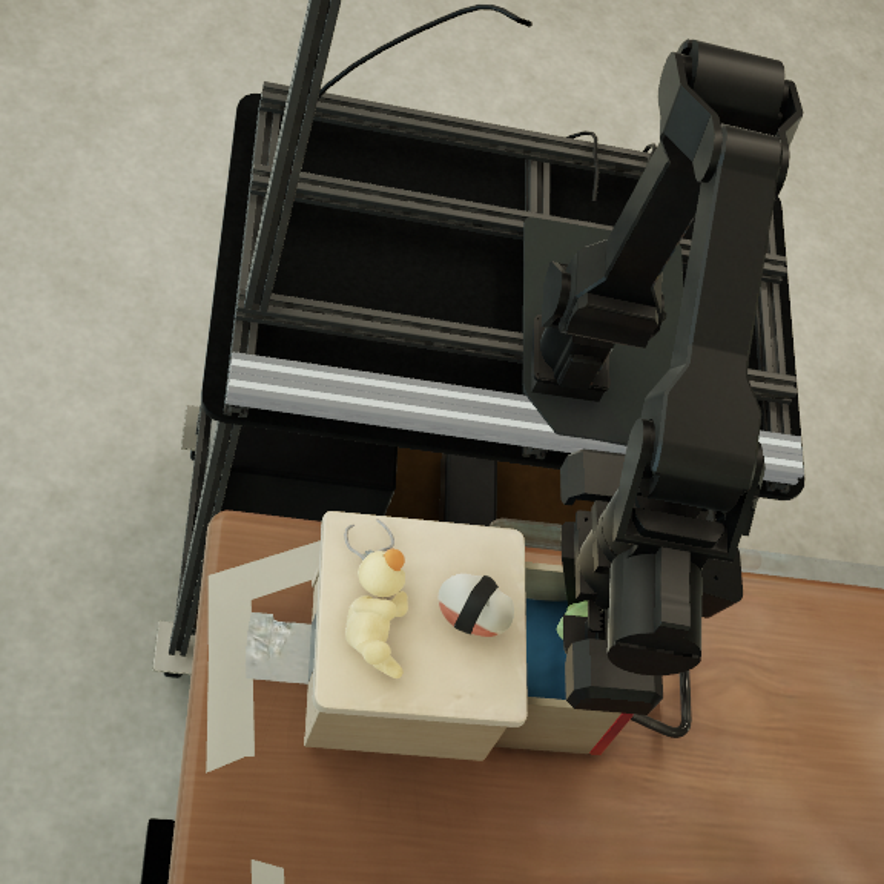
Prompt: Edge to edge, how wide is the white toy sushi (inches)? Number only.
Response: 2.0

